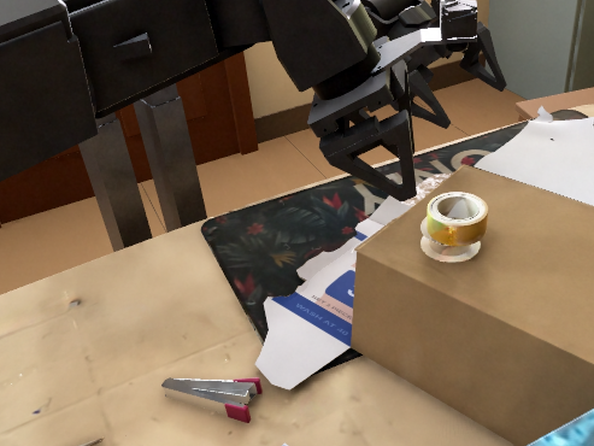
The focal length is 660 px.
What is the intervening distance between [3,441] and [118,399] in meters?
0.11

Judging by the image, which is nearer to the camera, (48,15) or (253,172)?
(48,15)

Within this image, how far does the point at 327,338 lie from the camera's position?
696 millimetres

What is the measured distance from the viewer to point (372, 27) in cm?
48.6

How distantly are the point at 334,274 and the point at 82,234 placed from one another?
1654 mm

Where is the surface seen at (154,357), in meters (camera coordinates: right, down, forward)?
(-0.152, 0.144, 0.710)

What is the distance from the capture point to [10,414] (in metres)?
0.67

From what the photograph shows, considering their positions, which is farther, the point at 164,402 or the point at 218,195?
the point at 218,195

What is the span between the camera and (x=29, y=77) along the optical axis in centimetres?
36.8

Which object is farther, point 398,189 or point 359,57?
point 398,189

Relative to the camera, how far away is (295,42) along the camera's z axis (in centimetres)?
46.4

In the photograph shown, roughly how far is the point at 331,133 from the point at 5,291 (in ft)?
5.95

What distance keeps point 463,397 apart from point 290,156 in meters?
2.00

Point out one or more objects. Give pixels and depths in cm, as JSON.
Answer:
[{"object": "yellow tape roll", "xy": [435, 226], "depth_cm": 56.5}, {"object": "white spool", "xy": [470, 251], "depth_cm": 58.6}]

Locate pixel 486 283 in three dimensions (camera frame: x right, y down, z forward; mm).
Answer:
(159, 51, 552)

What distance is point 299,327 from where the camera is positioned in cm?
71.2

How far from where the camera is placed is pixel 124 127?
2.35 m

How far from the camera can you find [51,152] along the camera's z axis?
41.1 cm
